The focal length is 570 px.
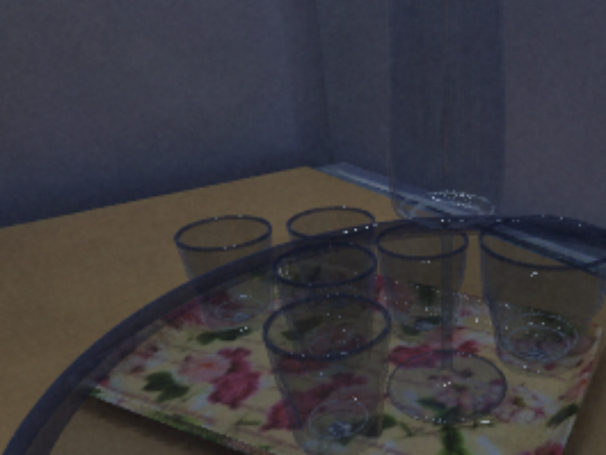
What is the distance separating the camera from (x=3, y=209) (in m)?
0.779

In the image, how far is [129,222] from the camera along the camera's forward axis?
706 millimetres

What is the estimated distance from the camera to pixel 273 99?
0.891m

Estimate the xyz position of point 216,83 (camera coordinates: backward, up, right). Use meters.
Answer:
(-0.850, 0.184, -0.093)

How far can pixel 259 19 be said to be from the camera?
855 millimetres

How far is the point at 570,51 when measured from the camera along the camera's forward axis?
512mm

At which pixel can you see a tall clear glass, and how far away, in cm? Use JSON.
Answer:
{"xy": [456, 60], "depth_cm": 24.9}

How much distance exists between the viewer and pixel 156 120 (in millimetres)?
828

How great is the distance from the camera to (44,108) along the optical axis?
2.536 feet

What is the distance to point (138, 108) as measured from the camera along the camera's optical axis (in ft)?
2.676
